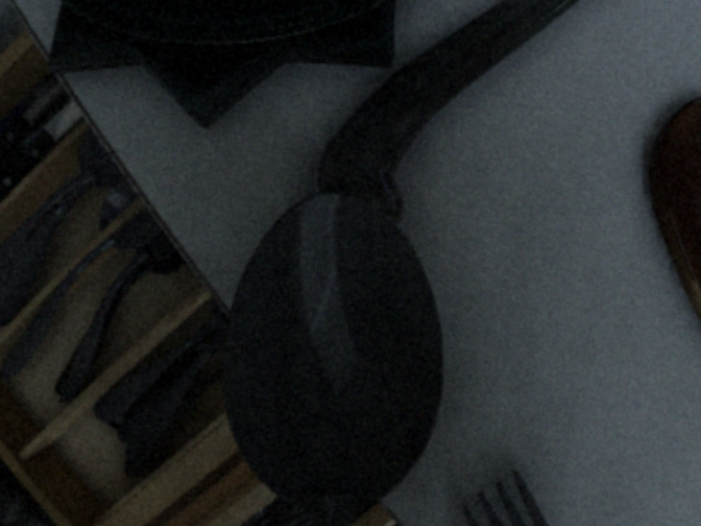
(1) Which of the spot at pixel (163, 386) and the long serving utensil at pixel (369, 137) is the camera farther from?
Solution: spot at pixel (163, 386)
(2) Which of the spot at pixel (36, 62) and the grey spoon at pixel (347, 420) is the camera farther from?
Solution: spot at pixel (36, 62)
(3) Please tell me the depth of the spot at pixel (153, 259) as seen from the camera. [millimetres]
Solution: 296
(4) Less than 600 mm between the lens and the spot at pixel (0, 17)?
Solution: yes
(5) Along the viewing direction, how far away is the spot at pixel (161, 261)? [millimetres]
Solution: 302
